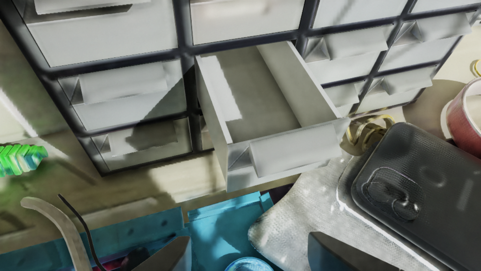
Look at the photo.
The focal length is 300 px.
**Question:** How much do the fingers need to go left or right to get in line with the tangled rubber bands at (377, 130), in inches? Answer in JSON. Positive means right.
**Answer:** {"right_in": 3.5}

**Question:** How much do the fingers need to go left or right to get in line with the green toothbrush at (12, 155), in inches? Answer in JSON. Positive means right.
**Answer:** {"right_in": -4.6}

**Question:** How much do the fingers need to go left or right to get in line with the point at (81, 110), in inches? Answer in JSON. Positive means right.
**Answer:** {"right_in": -2.7}

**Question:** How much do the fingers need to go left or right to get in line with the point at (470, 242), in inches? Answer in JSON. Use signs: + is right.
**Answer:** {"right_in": 4.2}

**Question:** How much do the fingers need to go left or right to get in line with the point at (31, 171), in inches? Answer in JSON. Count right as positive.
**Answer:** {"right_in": -4.6}

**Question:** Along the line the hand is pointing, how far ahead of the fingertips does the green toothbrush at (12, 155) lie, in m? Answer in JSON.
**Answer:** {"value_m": 0.063}

